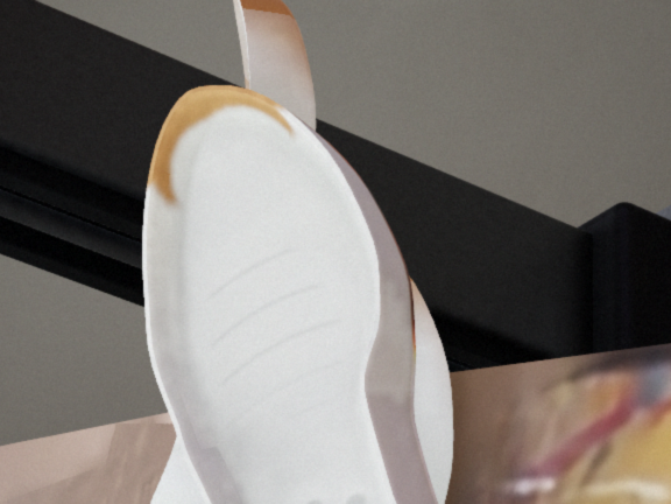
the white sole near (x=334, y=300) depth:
1.02 m
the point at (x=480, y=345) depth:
1.78 m
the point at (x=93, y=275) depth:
1.71 m
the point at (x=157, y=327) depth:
1.05 m
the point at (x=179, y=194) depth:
1.06 m
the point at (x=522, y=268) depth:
1.81 m
